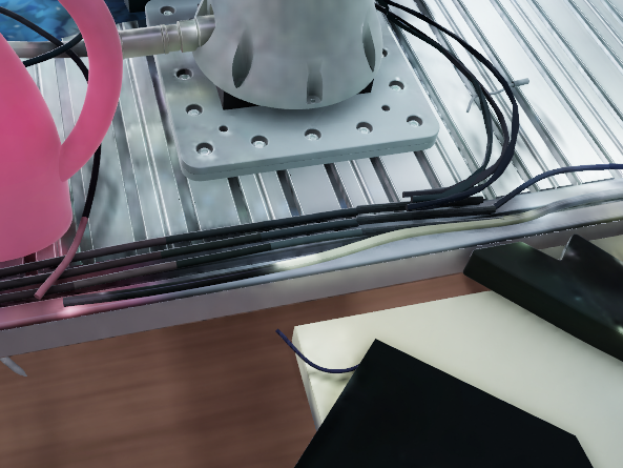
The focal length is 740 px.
Which has more distance from the camera: the point at (509, 64) or the point at (343, 34)?
The point at (509, 64) is the more distant one.
Depth difference? the point at (60, 69) vs. the point at (520, 276).
Around 102 millimeters deeper.
Camera-to-point at (444, 410) range?
Roughly 511 millimeters.
